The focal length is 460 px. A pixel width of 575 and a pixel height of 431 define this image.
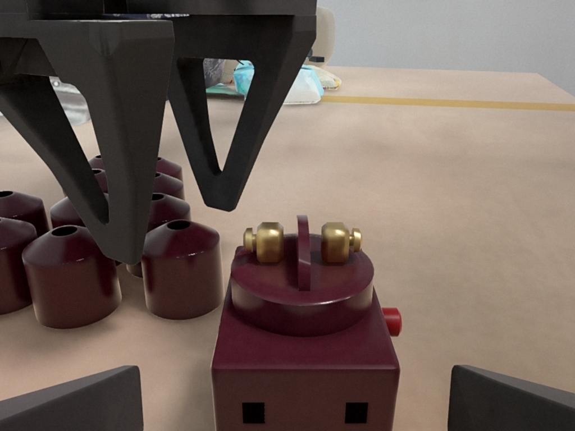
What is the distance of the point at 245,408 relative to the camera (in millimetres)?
83

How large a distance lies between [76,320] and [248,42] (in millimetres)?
115

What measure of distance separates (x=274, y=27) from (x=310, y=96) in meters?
0.442

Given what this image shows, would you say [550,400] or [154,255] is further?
[154,255]

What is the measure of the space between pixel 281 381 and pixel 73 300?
0.353 ft

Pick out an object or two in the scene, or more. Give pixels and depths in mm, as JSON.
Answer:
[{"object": "green slab", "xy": [229, 93], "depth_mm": 614}, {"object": "dark red cap", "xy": [59, 290], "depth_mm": 157}]

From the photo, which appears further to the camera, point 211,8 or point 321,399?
point 211,8

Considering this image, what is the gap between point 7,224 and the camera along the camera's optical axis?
171mm

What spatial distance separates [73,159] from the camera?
0.454ft

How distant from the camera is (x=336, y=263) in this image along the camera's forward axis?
95mm

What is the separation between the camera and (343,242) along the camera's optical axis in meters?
0.093

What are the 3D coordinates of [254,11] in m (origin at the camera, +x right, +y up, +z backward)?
(-0.009, 0.058, -0.129)

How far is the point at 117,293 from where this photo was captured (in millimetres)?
175

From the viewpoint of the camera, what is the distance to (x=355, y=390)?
0.081 m

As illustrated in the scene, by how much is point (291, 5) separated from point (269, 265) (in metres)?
0.093

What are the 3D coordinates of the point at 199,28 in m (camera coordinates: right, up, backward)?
(-0.032, 0.069, -0.168)

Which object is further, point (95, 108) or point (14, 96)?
point (14, 96)

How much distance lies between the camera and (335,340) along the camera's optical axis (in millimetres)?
86
